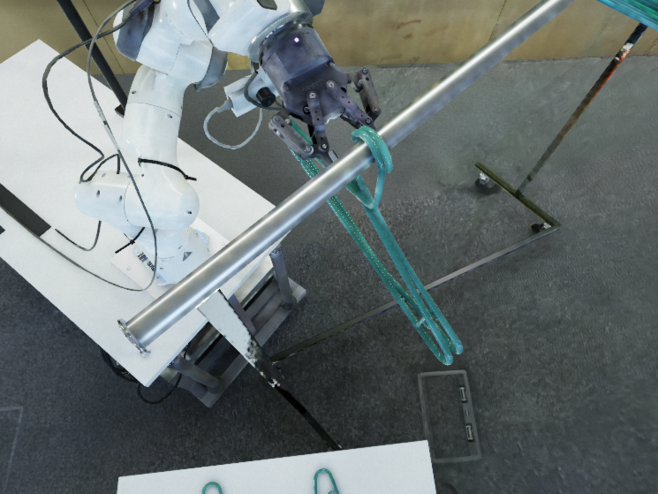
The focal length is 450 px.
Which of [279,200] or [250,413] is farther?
[279,200]

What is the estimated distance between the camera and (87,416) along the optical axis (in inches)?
73.01

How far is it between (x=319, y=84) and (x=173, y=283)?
0.898 metres

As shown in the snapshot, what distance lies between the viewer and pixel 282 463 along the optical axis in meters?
1.107

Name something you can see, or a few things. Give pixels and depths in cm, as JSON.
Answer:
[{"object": "clothes rack", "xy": [262, 231], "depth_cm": 39.8}, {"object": "green hanger", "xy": [435, 310], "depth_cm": 53.8}]

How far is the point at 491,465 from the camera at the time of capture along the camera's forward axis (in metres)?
1.756

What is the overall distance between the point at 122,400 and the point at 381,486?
4.091 ft

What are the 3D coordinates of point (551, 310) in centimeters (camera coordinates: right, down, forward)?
(101.8, 28.9, 200.2)

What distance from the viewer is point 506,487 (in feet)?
5.657

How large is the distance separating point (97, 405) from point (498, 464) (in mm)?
1619

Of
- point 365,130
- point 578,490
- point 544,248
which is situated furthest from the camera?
point 544,248

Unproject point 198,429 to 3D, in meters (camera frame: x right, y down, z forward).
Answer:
(-0.516, 0.724, 1.827)

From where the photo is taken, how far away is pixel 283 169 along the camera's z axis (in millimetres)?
2322

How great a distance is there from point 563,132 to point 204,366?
167.4 cm

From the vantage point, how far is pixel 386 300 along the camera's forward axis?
2.031 m

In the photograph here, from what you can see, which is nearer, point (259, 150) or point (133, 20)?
point (133, 20)

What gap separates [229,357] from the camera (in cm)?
187.5

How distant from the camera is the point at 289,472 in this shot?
1.099 m
